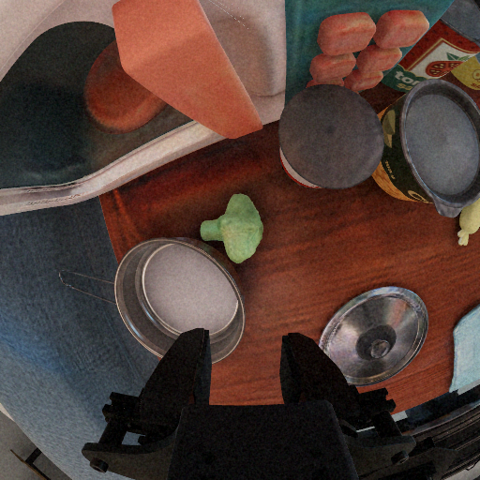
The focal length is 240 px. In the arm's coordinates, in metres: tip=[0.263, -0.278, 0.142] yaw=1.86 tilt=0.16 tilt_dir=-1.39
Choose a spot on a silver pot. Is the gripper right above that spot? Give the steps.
Silver pot: at (167, 275)
Spot straight below the gripper: (258, 294)
Offset right in the image ~ -0.069 m
Offset up in the image ~ 0.011 m
Image right, in the arm's axes = (cos(yaw), sin(yaw)) = (cos(1.86), sin(1.86)) = (-0.285, 0.958)
Image up, in the arm's axes = (-sin(yaw), cos(yaw)) = (-0.958, -0.285)
Move = offset right * image right + offset up * image up = -0.069 * (-0.285, 0.958) + 0.011 * (-0.958, -0.285) = (0.009, -0.069) m
Goal = tip + move = (0.263, -0.278) + (0.009, -0.069) = (0.272, -0.347) m
Length of the move = sqrt(0.009**2 + (-0.069)**2) = 0.070 m
Lined up (within 0.02 m)? 0.070 >= 0.02, so no
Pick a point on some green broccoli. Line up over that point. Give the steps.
Green broccoli: at (237, 222)
Spot straight below the gripper: (258, 294)
Offset right in the image ~ -0.010 m
Offset up in the image ~ 0.056 m
Image right, in the arm's axes = (cos(yaw), sin(yaw)) = (cos(1.86), sin(1.86)) = (-0.285, 0.958)
Image up, in the arm's axes = (-sin(yaw), cos(yaw)) = (-0.958, -0.285)
Move = offset right * image right + offset up * image up = -0.010 * (-0.285, 0.958) + 0.056 * (-0.958, -0.285) = (-0.051, -0.026) m
Goal = tip + move = (0.263, -0.278) + (-0.051, -0.026) = (0.212, -0.304) m
Length of the move = sqrt((-0.051)**2 + (-0.026)**2) = 0.057 m
Already lined up (within 0.02 m)? 0.057 >= 0.02, so no
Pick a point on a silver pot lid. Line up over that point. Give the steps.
Silver pot lid: at (382, 328)
Spot straight below the gripper: (258, 294)
Offset right in the image ~ 0.099 m
Offset up in the image ~ -0.025 m
Image right, in the arm's axes = (cos(yaw), sin(yaw)) = (cos(1.86), sin(1.86)) = (-0.285, 0.958)
Image up, in the arm's axes = (-sin(yaw), cos(yaw)) = (-0.958, -0.285)
Move = offset right * image right + offset up * image up = 0.099 * (-0.285, 0.958) + (-0.025) * (-0.958, -0.285) = (-0.004, 0.102) m
Goal = tip + move = (0.263, -0.278) + (-0.004, 0.102) = (0.259, -0.176) m
Length of the move = sqrt((-0.004)**2 + 0.102**2) = 0.102 m
Already lined up (within 0.02 m)? 0.102 >= 0.02, so no
